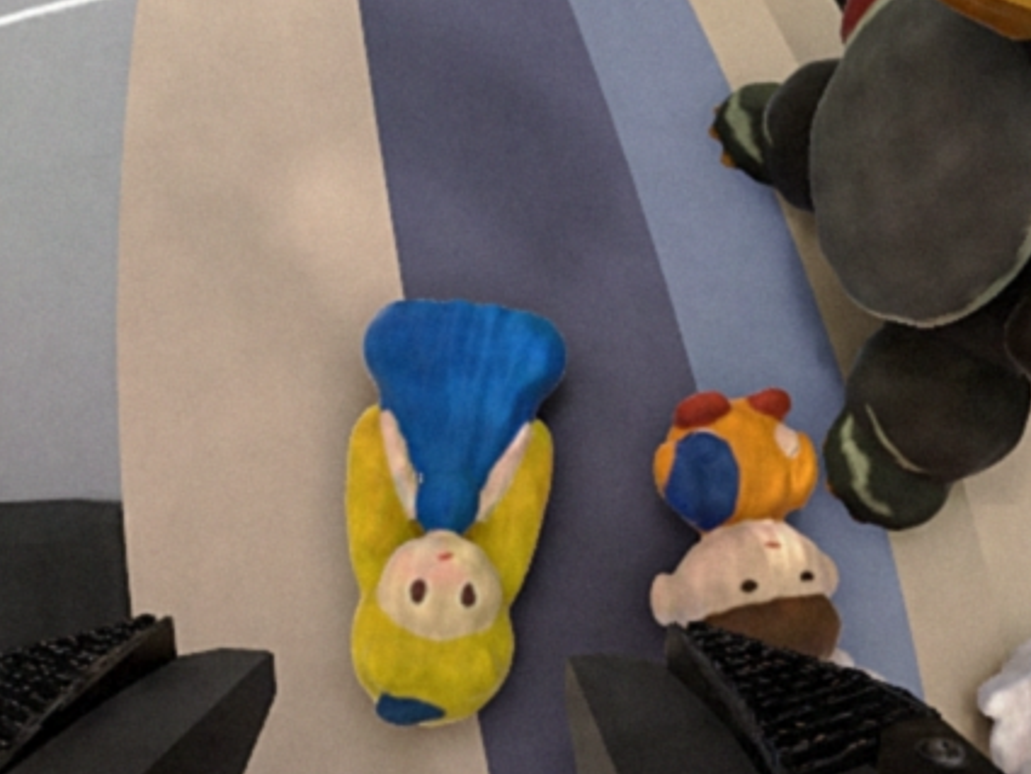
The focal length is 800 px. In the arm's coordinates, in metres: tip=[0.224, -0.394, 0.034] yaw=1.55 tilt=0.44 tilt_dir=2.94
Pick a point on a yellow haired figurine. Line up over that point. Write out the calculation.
Yellow haired figurine: pixel (440, 554)
Spot straight below the gripper: (418, 670)
Offset right in the image ≈ 0.003 m
Offset up in the image ≈ 0.025 m
Image right, in the arm's axes = (cos(yaw), sin(yaw)) = (cos(1.55), sin(1.55)) = (0.021, 1.000)
Image up, in the arm's axes = (-sin(yaw), cos(yaw)) = (-1.000, 0.021)
Move = offset right × image right + offset up × image up = 0.003 × (0.021, 1.000) + 0.025 × (-1.000, 0.021) = (-0.025, 0.004) m
New position = tip + move = (0.224, -0.394) + (-0.025, 0.004) = (0.199, -0.390) m
Distance to move = √((-0.025)² + 0.004²) = 0.025 m
Already lined up (within 0.02 m)? 0.025 ≥ 0.02, so no
